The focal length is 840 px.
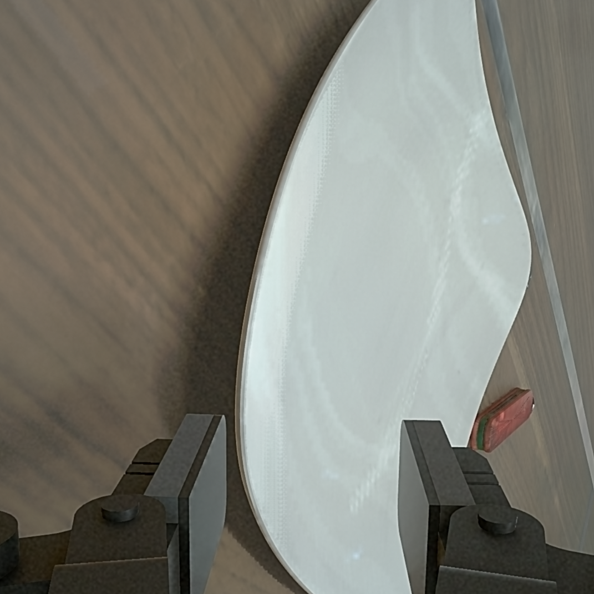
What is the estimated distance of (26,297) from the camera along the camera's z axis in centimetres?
16.6

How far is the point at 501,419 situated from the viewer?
1.508ft

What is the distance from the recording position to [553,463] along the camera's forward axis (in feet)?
2.145

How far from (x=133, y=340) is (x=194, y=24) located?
3.07 inches

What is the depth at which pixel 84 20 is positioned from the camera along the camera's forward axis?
0.561ft

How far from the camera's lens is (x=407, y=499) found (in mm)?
143

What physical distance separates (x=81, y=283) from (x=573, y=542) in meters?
0.710

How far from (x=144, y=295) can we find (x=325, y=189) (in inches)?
3.08

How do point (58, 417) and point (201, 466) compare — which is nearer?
point (201, 466)

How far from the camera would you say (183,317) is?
212 millimetres

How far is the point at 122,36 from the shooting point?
18.1 cm

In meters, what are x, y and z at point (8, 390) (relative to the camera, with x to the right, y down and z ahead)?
(-0.057, 0.018, 0.165)

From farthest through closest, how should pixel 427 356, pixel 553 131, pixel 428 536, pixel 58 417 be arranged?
pixel 553 131 > pixel 427 356 > pixel 58 417 > pixel 428 536

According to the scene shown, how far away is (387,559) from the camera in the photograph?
0.317m

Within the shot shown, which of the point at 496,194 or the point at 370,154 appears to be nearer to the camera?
the point at 370,154

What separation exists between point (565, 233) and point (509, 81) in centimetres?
19.3

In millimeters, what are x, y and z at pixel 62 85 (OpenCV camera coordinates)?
(-47, -43, 168)
